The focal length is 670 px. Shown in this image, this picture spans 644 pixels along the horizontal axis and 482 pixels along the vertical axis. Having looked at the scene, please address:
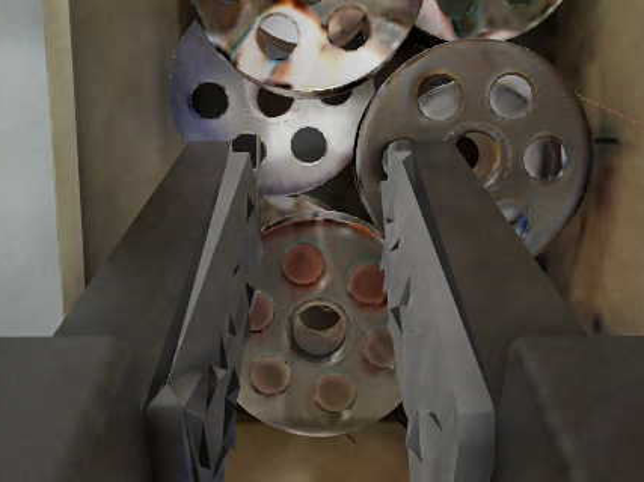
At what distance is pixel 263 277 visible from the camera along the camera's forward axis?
76 mm

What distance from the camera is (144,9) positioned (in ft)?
0.252

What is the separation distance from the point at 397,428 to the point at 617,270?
4.0 centimetres

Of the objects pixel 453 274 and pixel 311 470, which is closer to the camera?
pixel 453 274

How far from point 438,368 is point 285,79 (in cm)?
4.3

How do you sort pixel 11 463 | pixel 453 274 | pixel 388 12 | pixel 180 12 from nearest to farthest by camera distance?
1. pixel 11 463
2. pixel 453 274
3. pixel 388 12
4. pixel 180 12

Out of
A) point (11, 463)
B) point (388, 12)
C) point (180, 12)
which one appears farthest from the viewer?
point (180, 12)

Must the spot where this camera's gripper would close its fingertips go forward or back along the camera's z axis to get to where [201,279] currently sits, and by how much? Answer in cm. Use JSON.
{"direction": "back", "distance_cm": 2.6}

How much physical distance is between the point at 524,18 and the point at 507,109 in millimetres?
16

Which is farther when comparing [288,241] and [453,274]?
[288,241]

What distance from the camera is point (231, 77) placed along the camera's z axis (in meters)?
0.084

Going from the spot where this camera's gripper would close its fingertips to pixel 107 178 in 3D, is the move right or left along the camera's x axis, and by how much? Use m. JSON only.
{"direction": "left", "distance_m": 0.021}

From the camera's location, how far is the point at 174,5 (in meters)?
0.090

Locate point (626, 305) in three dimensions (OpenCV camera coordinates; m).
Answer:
(0.034, 0.007, 0.074)

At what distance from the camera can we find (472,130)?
0.074 meters

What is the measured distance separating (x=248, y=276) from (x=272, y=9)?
2.9 centimetres

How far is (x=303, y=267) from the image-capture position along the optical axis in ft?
0.252

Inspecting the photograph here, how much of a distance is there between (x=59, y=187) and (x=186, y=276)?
0.066 ft

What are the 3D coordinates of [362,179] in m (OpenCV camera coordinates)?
(0.005, -0.007, 0.075)

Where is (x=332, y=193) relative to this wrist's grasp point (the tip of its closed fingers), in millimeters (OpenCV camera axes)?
(2, -4, 24)

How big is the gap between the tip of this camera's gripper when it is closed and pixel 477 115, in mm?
20

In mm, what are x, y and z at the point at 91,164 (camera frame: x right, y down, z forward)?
(-21, -7, 61)

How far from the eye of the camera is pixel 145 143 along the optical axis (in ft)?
0.253

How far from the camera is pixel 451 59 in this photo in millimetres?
73

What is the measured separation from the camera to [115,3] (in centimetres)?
6.7
